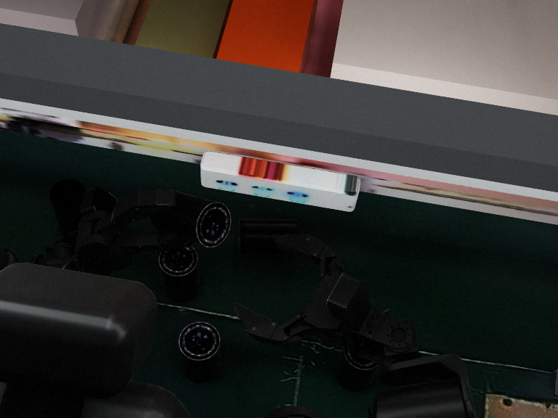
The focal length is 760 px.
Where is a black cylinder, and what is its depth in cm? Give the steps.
Pixel: (211, 231)
Edge pixels: (170, 209), (229, 230)
Apparent size = √((229 - 170)² + (230 - 209)²) = 63 px
Physical size ≈ 8.5 cm
Distance = focal length · physical size / apparent size = 760 · 8.5 / 63 = 102.5 cm
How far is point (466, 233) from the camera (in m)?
1.38
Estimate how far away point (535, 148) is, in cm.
45.3
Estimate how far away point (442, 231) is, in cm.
137.8
